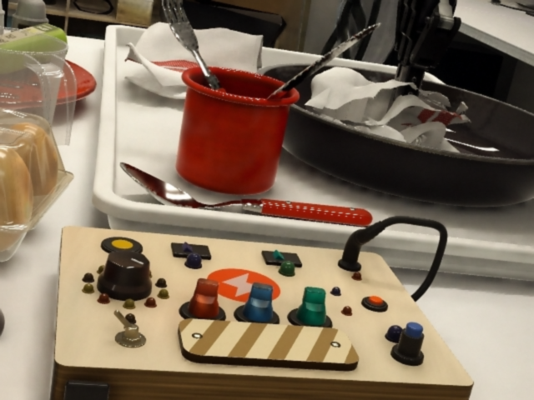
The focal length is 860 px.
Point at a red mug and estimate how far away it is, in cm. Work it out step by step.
Position in the image: (250, 140)
Edges: (181, 121), (282, 142)
Span in the image = √((282 - 181)² + (142 - 121)²) = 103 px
True span ≈ 7.9 cm
Distance from the camera = focal length × true span / span in the image = 860 × 7.9 / 103 = 66.0 cm
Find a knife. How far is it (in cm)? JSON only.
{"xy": [286, 86], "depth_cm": 61.6}
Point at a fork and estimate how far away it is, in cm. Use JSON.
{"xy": [183, 38], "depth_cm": 69.0}
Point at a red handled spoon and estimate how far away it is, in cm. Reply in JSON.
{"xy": [178, 197], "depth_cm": 62.4}
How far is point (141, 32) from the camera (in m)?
1.116
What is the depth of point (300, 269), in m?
0.494
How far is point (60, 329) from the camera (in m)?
0.384
